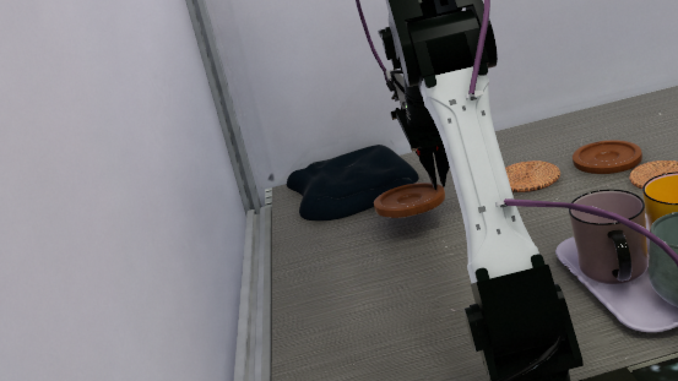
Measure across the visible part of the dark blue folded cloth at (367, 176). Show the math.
Physical span ≈ 19.6 cm
Opposite edges: (301, 199), (408, 163)
Span in the image = sqrt((408 - 301)^2 + (199 - 163)^2) = 113 px
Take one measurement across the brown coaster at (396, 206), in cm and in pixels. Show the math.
Physical span ≈ 10.6 cm
Opposite edges: (375, 208), (444, 191)
Span in the image = sqrt((444 - 375)^2 + (208 - 191)^2) = 71 px
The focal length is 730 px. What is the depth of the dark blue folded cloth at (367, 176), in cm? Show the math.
Depth = focal length * physical span / span in the image = 730 * 19.6 / 113 = 126.6 cm
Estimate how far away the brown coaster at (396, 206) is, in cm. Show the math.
Depth = focal length * physical span / span in the image = 730 * 10.6 / 71 = 109.0 cm
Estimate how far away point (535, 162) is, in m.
1.219
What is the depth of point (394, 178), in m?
1.231
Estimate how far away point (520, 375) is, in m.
0.616
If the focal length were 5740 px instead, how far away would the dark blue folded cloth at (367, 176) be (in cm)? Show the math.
Depth = focal length * physical span / span in the image = 5740 * 19.6 / 113 = 995.6 cm
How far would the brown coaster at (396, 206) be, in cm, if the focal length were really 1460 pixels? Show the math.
Depth = focal length * physical span / span in the image = 1460 * 10.6 / 71 = 218.0 cm
